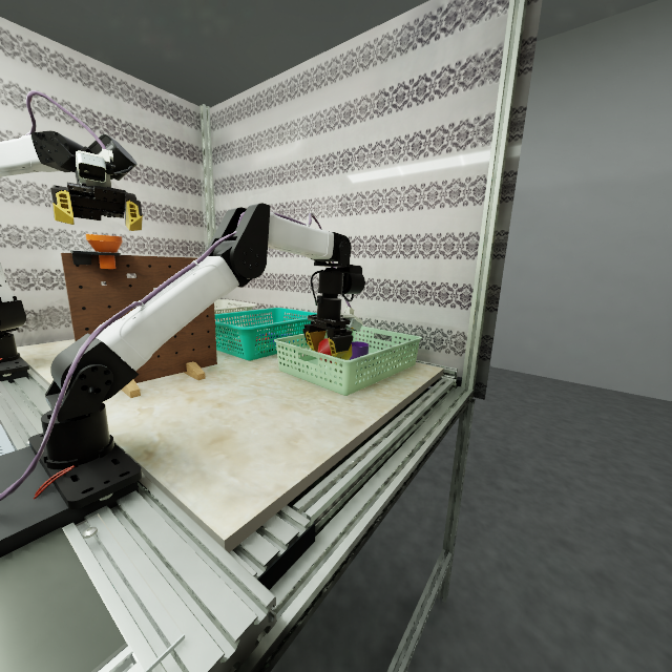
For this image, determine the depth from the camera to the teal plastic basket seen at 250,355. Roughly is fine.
34 in

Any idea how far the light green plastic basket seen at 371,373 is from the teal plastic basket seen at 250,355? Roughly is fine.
14 in

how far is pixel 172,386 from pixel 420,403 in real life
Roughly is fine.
22 in

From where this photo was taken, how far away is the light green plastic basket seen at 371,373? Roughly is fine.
28 in

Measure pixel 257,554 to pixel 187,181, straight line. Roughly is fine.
58 in

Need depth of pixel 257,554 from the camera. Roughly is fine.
12 in

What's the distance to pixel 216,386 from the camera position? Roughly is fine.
27 in

